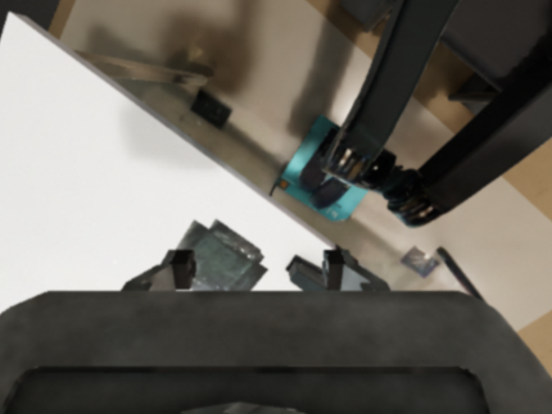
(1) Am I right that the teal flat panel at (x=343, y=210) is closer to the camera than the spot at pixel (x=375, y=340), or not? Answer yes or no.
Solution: no
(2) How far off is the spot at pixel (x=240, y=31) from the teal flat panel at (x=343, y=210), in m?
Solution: 0.770m
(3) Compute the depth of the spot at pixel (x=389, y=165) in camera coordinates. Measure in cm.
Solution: 62.7cm
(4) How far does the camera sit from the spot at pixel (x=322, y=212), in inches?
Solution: 47.4in
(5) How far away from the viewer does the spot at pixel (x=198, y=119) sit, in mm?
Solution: 1164mm
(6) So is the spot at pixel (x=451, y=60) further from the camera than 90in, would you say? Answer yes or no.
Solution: no
